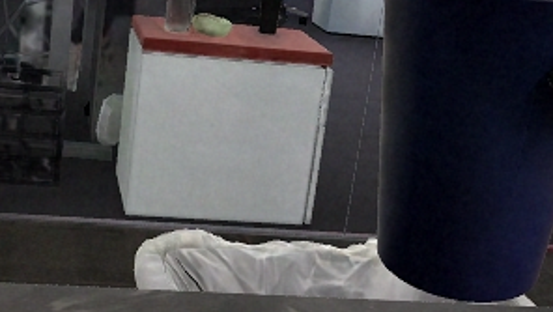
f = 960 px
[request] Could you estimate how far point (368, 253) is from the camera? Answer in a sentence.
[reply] The depth is 981 mm.
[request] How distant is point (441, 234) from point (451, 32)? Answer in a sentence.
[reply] My estimate is 76 mm.
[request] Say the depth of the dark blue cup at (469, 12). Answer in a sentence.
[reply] It's roughly 313 mm from the lens.
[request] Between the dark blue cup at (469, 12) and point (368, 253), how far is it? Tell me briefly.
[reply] Around 683 mm, point to point.
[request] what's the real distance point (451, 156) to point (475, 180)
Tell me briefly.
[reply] Best guess: 12 mm.
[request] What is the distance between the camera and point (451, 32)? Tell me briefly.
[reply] 319 mm from the camera.
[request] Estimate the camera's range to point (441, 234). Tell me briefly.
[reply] Roughly 353 mm.
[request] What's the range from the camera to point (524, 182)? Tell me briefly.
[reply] Approximately 340 mm.
